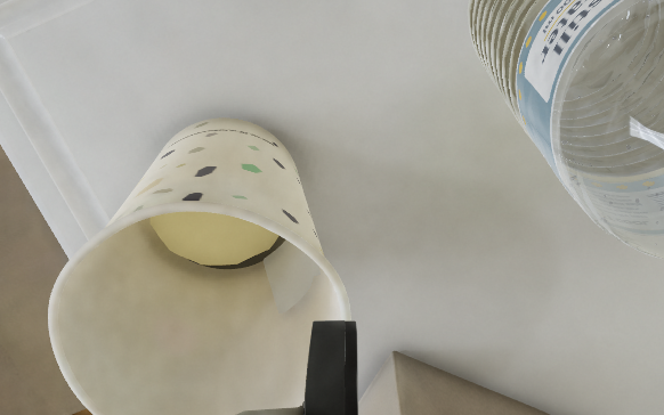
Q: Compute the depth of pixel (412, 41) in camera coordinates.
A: It's roughly 15.0 inches from the lens.
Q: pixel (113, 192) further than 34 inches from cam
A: No.
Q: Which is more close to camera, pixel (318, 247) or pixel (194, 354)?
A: Should be pixel (318, 247).
